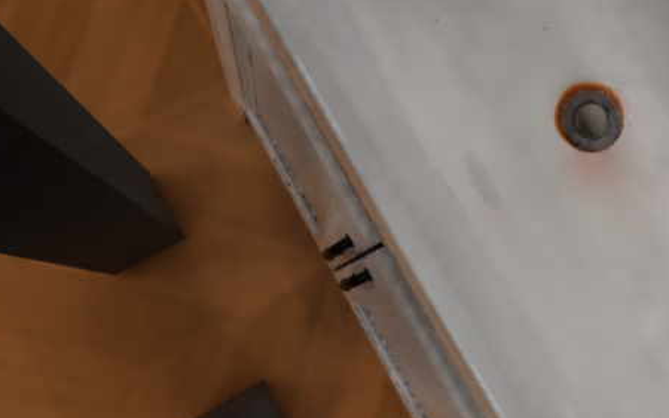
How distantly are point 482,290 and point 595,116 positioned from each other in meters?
0.269

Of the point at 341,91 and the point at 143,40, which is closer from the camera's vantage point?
the point at 341,91

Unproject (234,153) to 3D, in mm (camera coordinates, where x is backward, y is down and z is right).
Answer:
(-1203, -103, -188)

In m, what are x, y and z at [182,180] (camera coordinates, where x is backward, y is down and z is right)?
(-1.188, -0.052, -0.282)

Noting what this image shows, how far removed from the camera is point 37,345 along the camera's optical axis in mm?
1123

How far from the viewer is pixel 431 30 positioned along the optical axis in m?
0.561

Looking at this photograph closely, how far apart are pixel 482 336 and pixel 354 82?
0.623 feet

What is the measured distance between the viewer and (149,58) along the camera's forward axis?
3.999 ft

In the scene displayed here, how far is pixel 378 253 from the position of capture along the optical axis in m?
0.533

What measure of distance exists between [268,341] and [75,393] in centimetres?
34.5

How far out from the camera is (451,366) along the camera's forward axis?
1.691 feet

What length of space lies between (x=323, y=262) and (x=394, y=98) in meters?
0.754

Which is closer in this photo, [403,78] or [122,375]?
[403,78]

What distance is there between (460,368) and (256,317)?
0.779 metres

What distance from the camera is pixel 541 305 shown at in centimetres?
48.4

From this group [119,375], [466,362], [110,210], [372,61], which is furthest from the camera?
[119,375]

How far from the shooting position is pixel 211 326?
1.151 meters

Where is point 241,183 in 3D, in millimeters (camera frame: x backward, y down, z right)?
(-1195, -47, -174)

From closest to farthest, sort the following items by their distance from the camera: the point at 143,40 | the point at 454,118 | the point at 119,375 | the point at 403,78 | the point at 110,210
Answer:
the point at 403,78
the point at 454,118
the point at 110,210
the point at 119,375
the point at 143,40

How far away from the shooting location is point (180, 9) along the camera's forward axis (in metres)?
1.239

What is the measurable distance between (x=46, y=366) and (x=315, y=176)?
70.4cm

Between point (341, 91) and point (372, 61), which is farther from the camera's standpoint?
point (372, 61)

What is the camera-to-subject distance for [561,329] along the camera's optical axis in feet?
1.600
